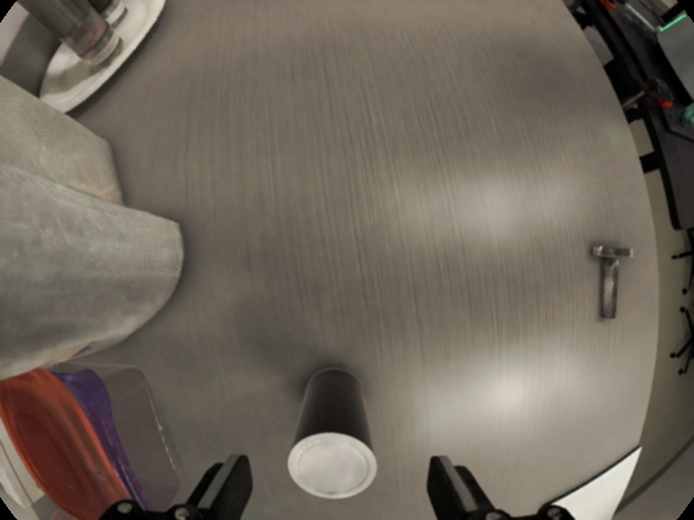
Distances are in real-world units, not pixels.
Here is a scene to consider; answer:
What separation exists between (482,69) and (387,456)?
13.71 inches

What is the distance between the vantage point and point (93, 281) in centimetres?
10.8

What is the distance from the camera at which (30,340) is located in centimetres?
7.6

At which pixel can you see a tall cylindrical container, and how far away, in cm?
(101, 42), 16.9 cm

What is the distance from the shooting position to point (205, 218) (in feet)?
0.651

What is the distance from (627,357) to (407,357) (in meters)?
0.271

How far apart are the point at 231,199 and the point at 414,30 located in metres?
0.227

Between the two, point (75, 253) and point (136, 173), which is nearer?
point (75, 253)

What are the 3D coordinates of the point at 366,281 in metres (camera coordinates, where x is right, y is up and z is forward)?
(0.013, -0.015, 0.199)

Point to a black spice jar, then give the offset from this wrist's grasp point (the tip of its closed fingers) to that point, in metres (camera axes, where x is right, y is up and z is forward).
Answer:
[332,401], offset (-0.004, 0.014, 0.035)

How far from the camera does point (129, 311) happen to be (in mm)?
151

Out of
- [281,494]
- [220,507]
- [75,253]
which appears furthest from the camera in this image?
[281,494]

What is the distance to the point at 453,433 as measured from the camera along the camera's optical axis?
196mm

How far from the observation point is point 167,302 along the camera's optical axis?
0.637 ft

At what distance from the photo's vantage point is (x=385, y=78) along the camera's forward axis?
0.205 metres

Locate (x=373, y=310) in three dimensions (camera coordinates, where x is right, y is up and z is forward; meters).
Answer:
(0.018, -0.035, 0.198)

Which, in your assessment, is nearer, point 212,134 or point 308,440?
point 308,440

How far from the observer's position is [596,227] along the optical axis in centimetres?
20.4

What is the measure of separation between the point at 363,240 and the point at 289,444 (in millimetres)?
169
